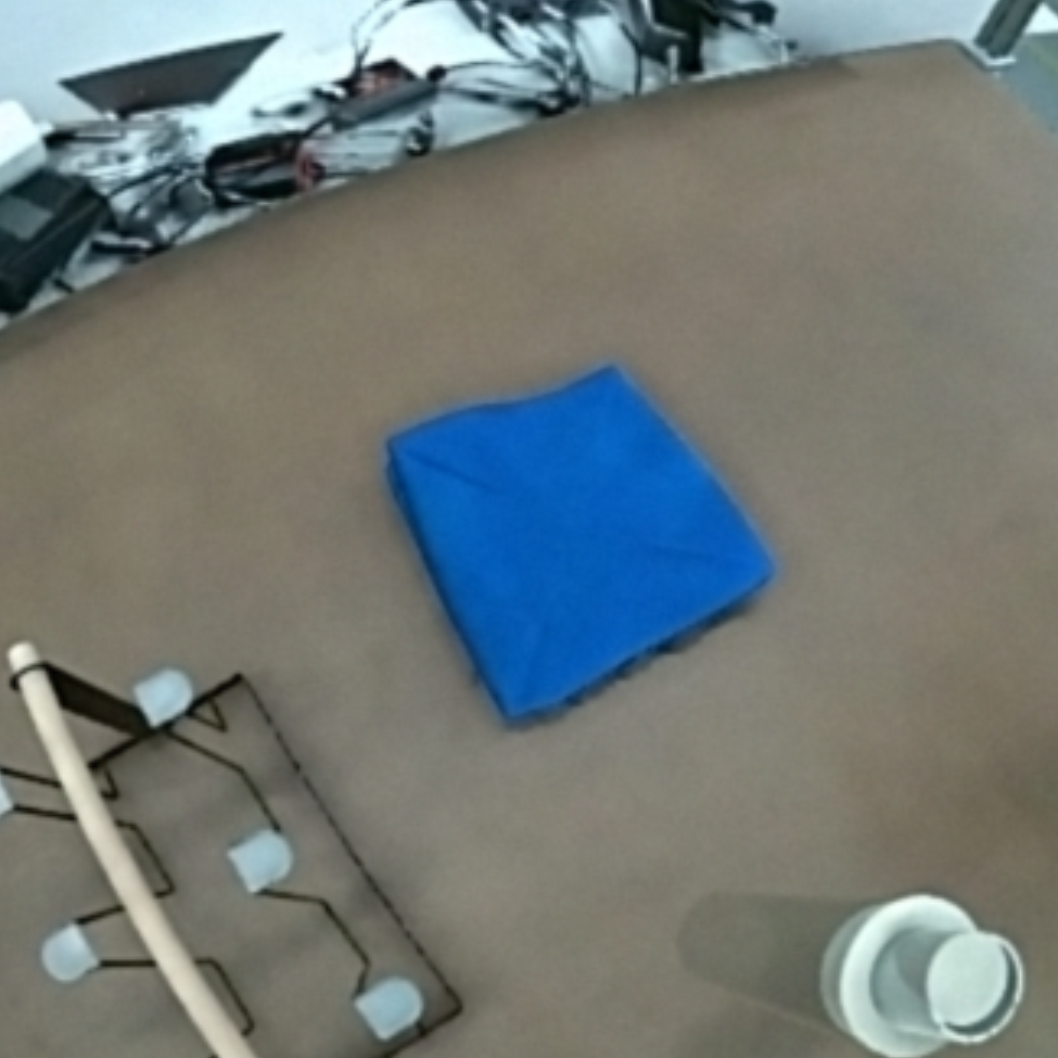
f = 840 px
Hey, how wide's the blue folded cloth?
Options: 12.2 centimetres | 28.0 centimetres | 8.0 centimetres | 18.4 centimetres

18.4 centimetres

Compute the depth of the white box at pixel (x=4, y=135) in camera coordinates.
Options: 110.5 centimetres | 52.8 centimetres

52.8 centimetres

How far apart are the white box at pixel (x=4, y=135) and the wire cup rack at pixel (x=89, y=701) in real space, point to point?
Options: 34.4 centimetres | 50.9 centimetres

50.9 centimetres

